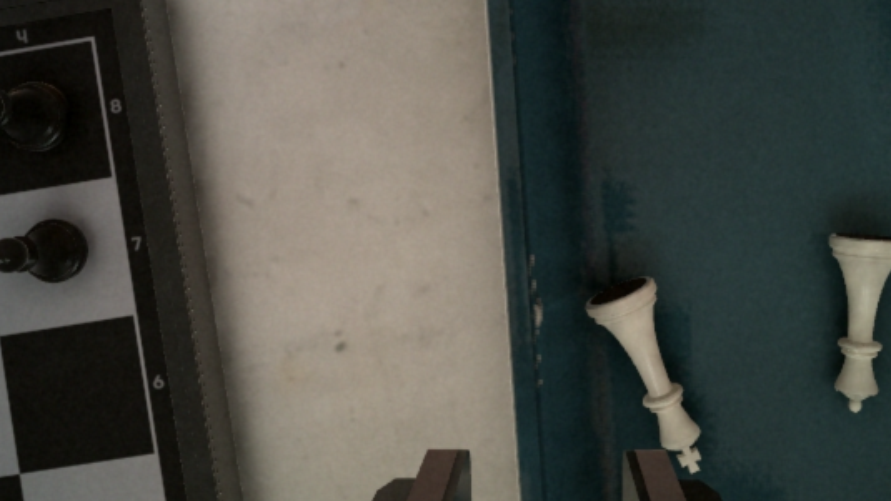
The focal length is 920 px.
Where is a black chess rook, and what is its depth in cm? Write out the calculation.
Position in the image: (44, 109)
Endpoints: (24, 83), (24, 149)
Apparent size = 149 - 83 = 66 px
Physical size ≈ 1.6 cm
Distance from the camera = focal length * physical size / apparent size = 920 * 1.6 / 66 = 22.3 cm
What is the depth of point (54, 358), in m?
0.232
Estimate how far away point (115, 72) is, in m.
0.232
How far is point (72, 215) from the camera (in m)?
0.232
